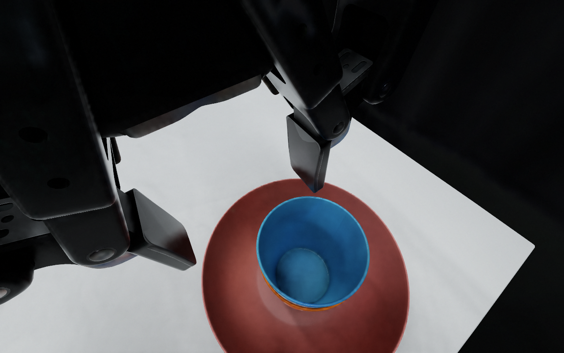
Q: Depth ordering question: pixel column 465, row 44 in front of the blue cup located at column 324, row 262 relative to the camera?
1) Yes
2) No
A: 2)
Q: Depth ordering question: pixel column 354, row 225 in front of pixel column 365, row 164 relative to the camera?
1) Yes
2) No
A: 1)
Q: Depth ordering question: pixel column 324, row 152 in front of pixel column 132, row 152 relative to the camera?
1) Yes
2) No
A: 1)
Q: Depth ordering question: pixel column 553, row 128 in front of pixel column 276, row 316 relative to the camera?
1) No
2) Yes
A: 1)
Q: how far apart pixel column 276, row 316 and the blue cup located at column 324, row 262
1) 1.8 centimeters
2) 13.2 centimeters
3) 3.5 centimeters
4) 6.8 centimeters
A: 4)
